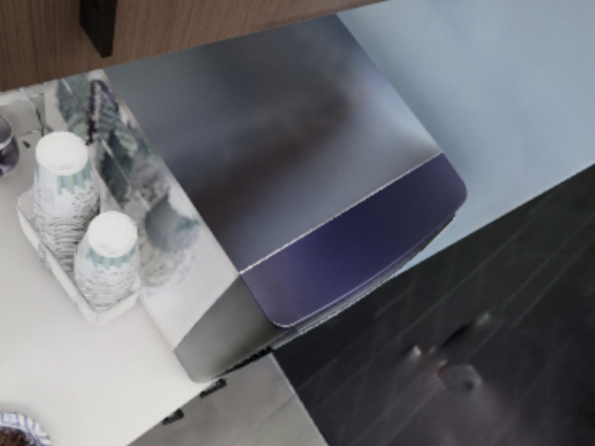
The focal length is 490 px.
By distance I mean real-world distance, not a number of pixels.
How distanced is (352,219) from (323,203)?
0.042 m

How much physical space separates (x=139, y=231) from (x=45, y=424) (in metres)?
0.346

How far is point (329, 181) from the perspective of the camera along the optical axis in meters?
0.622

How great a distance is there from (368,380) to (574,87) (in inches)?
60.89

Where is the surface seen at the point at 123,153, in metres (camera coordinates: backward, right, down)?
(-0.641, -0.224, -0.090)

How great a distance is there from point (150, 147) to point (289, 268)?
0.207 meters

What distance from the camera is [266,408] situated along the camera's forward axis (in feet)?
5.811

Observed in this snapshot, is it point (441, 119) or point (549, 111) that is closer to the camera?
point (549, 111)

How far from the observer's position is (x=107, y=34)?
0.310 m

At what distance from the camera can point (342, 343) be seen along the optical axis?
197.9cm

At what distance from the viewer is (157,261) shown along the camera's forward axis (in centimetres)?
73.3

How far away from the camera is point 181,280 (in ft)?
2.252

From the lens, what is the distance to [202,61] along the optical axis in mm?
624

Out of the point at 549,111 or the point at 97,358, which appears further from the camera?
the point at 97,358

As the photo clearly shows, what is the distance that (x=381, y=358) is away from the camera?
2017 millimetres

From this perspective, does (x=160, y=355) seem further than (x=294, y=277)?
Yes

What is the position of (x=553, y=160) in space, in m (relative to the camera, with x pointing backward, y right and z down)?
(-0.697, 0.367, -0.090)
